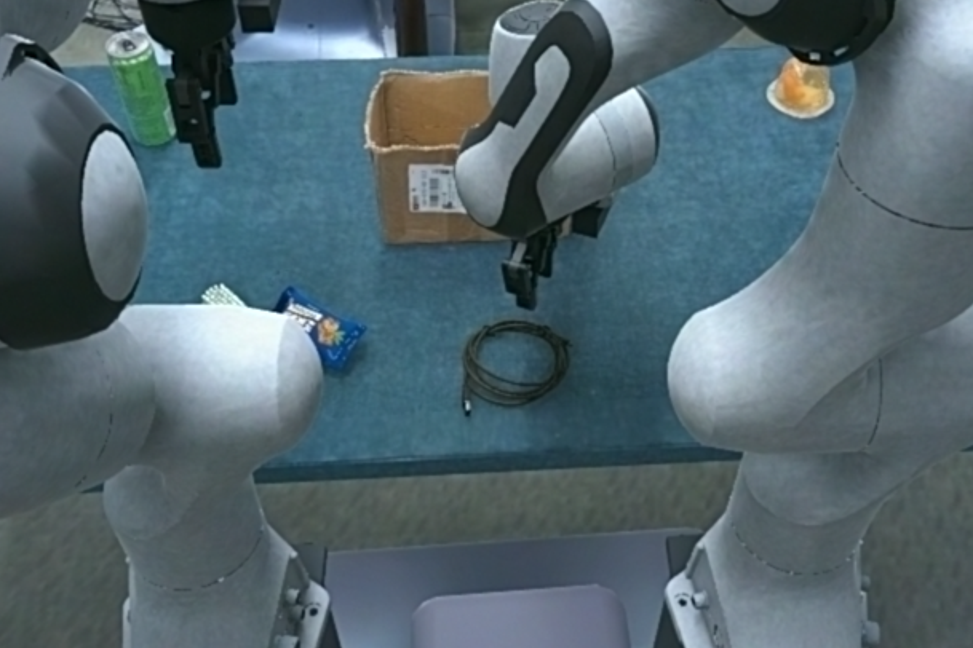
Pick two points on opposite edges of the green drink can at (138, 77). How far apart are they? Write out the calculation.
Actual span ~ 15.0 cm
Edges: (123, 32), (161, 144)
Apparent span = sqrt((161 - 123)**2 + (144 - 32)**2) = 118 px
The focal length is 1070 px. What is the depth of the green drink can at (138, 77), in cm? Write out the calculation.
Distance = focal length * actual span / apparent span = 1070 * 15.0 / 118 = 136.0 cm
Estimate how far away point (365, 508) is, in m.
1.943
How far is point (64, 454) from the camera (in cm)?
50.0
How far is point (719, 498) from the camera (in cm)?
196.6
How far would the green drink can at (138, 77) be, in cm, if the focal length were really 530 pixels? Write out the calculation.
Distance = focal length * actual span / apparent span = 530 * 15.0 / 118 = 67.4 cm
